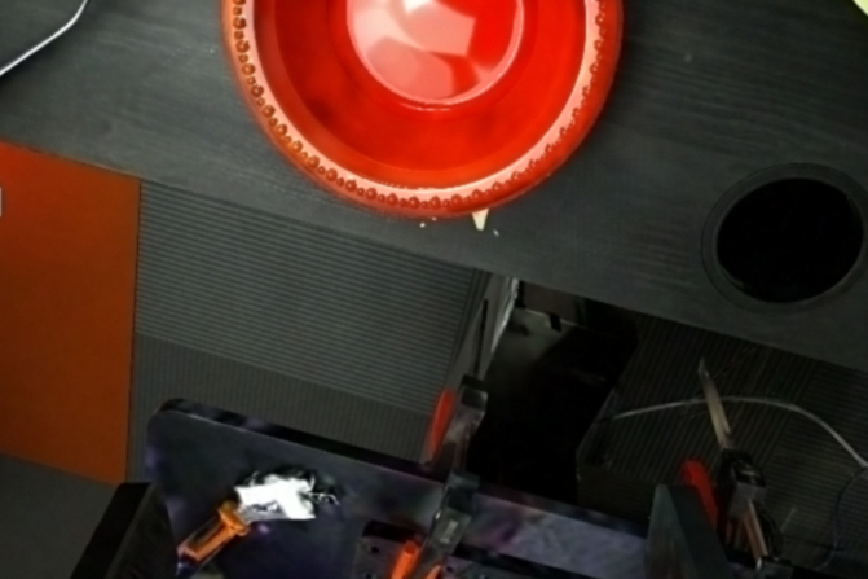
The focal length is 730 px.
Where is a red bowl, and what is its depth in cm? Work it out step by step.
Location: (467, 16)
Endpoints: (223, 28), (621, 28)
Apparent span = 621 - 223 = 398 px
Real span ~ 17.8 cm
Depth = focal length * real span / apparent span = 730 * 17.8 / 398 = 32.6 cm
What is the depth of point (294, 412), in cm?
144.8
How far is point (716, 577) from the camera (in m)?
0.109
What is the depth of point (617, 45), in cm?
31.2
